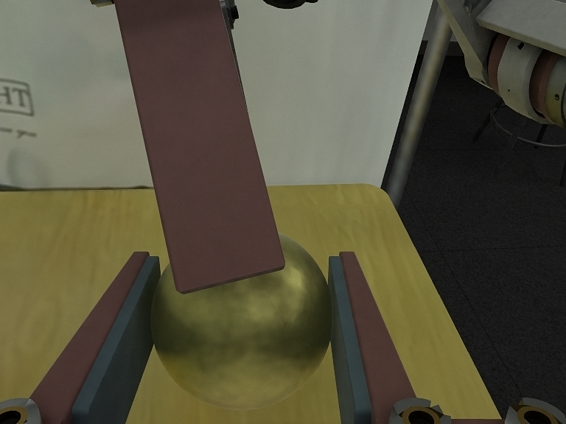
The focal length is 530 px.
1. I want to know how far the point at column 246, row 200 is from the camera. A rough figure will do.
10 cm.
2. What depth would a depth sensor at the camera report for the point at column 504, row 246? A rough figure will do.
177 cm.
3. the depth at the point at column 565, row 324? A rough figure will do.
153 cm.
4. Is distance camera to the point at column 413, row 149 smaller than 100 cm?
Yep.
5. Is it more than 19 cm from the camera to the point at column 542, row 77?
Yep.
6. what depth is the point at column 338, row 288 at
A rough figure will do.
13 cm.
